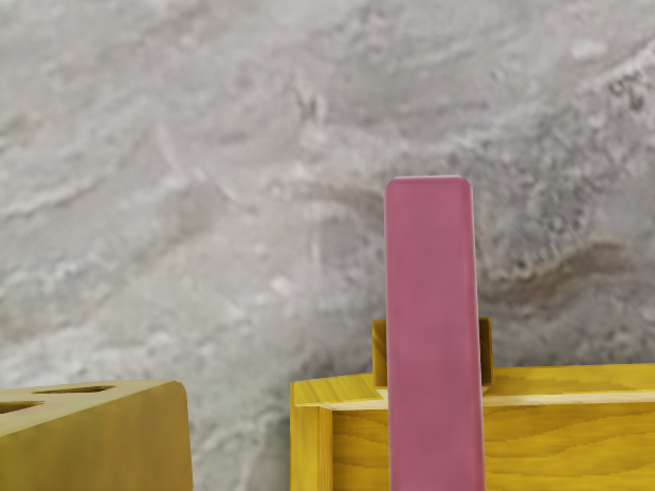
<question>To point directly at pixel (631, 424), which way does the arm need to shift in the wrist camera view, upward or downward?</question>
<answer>down</answer>
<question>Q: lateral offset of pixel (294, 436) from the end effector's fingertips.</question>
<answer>left 2.1 centimeters</answer>
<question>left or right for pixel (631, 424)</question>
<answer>right</answer>
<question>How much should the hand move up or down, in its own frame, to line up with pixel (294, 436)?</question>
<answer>down 3.1 centimeters</answer>
